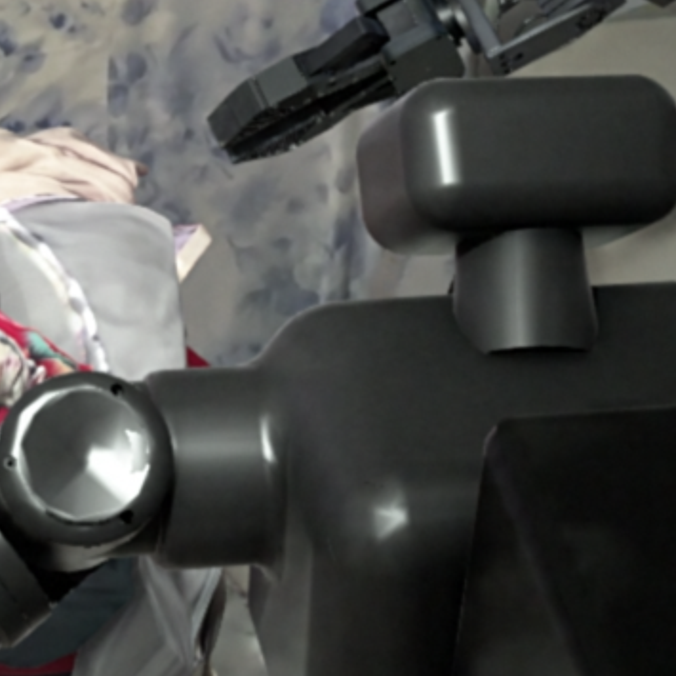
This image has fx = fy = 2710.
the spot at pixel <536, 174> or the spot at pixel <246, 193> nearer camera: spot at pixel <536, 174>
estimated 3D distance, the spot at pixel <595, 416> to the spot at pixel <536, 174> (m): 0.20
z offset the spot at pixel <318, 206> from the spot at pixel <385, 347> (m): 1.80
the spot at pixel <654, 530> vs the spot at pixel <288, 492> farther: spot at pixel <288, 492>
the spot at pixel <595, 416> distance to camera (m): 1.17
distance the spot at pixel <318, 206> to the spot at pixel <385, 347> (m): 1.81
